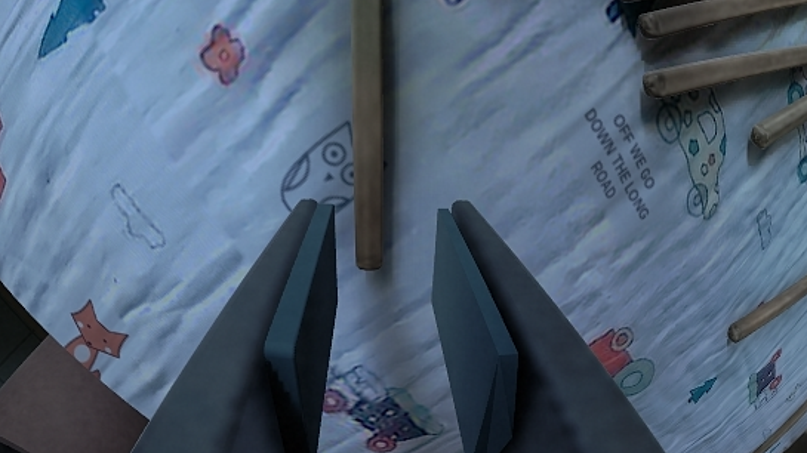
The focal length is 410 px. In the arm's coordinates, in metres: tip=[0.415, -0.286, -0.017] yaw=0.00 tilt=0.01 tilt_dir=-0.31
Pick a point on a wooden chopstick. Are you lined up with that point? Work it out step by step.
Wooden chopstick: pixel (363, 36)
Spot straight below the gripper: (382, 221)
Gap right in the image: about -0.004 m
Gap up in the image: about 0.042 m
Image right, in the arm's axes = (cos(yaw), sin(yaw)) = (cos(0.00), sin(0.00)) = (1.000, 0.000)
Image up, in the arm's axes = (-sin(yaw), cos(yaw)) = (0.000, 1.000)
Move = gap right * image right + gap up * image up = -0.004 * (1.000, 0.000) + 0.042 * (0.000, 1.000) = (-0.004, 0.042) m
Goal = tip + move = (0.415, -0.286) + (-0.004, 0.042) = (0.411, -0.244) m
Distance to move = sqrt((-0.004)^2 + 0.042^2) = 0.042 m
Lined up (within 0.02 m)? 0.042 >= 0.02, so no
